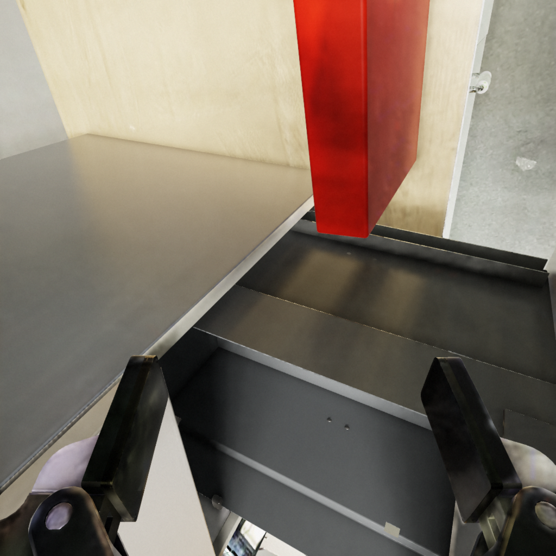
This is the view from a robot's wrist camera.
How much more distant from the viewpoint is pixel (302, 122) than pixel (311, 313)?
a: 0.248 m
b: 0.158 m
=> b
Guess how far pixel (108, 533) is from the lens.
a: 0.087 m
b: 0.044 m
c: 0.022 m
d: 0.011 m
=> a
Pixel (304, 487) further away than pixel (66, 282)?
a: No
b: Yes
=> b
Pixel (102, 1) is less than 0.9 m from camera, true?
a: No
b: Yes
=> b
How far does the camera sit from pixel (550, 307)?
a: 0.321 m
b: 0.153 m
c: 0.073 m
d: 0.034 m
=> a
